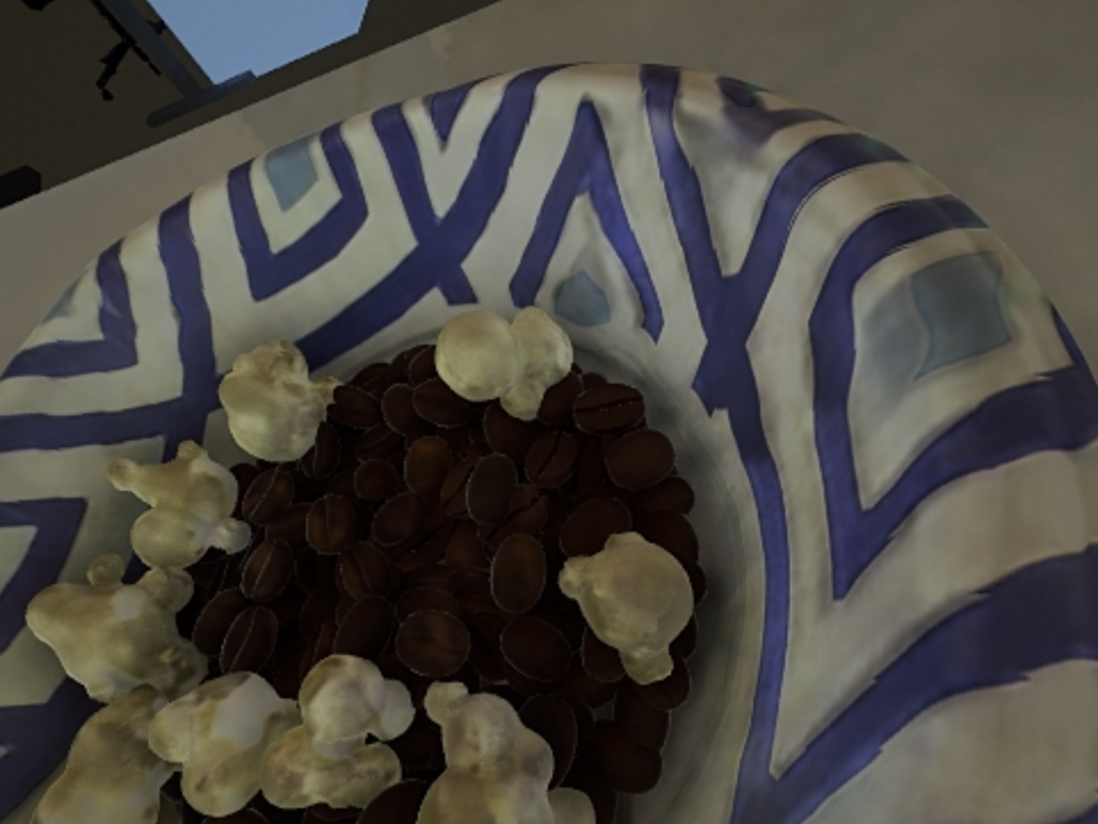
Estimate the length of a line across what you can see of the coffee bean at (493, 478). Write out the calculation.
Real size ≈ 1.0 cm
Edges: (479, 522), (502, 454)
Size in pixels = √((502 − 479)² + (522 − 454)²) = 72 px
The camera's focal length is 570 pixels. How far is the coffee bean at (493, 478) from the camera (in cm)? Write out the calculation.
Distance from the camera = focal length × real size / size in pixels = 570 × 1.0 / 72 = 7.9 cm
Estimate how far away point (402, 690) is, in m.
0.074
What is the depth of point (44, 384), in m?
0.095
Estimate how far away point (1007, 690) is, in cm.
3.3
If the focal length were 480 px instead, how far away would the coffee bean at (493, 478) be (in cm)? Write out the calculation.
Distance from the camera = focal length × real size / size in pixels = 480 × 1.0 / 72 = 6.7 cm
